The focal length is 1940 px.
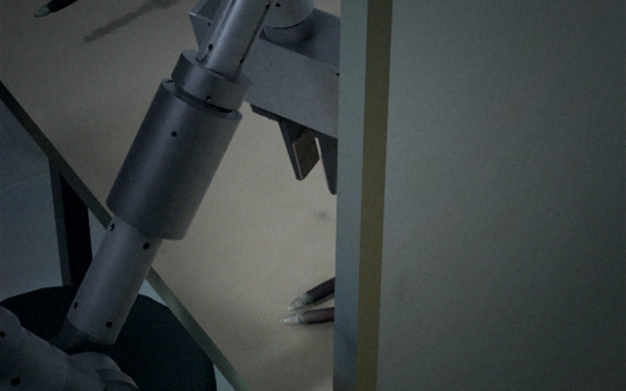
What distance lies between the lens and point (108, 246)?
131.1cm

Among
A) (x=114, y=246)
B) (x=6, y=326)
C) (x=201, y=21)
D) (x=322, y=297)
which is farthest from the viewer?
(x=322, y=297)

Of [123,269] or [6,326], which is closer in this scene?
[6,326]

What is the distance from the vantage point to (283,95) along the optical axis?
1.412 m

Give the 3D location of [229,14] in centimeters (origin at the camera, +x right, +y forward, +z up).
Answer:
(-5.5, 126.2, 11.8)

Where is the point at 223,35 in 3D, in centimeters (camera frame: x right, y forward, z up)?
(-5.8, 126.4, 10.4)

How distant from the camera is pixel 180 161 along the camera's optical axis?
1.274m

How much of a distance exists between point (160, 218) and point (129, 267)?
0.047m

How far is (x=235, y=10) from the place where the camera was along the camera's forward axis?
4.133 feet

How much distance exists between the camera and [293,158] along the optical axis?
58.78 inches

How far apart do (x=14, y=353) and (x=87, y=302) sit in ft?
0.348

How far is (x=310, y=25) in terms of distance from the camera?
136.8cm

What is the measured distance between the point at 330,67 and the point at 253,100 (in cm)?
11.1

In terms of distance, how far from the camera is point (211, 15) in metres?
1.396

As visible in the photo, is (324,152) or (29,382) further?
(324,152)

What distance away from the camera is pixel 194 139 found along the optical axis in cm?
127.0

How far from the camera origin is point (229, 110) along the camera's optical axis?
1.284 m

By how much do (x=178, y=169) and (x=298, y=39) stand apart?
0.152 metres

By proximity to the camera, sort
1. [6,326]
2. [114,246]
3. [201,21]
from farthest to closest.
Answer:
[201,21] → [114,246] → [6,326]

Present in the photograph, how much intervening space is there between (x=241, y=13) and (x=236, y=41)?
0.063 ft

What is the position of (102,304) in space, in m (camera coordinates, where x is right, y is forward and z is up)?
(-0.143, 1.317, -0.074)

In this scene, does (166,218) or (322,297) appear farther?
(322,297)

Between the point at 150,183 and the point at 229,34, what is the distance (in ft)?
0.366
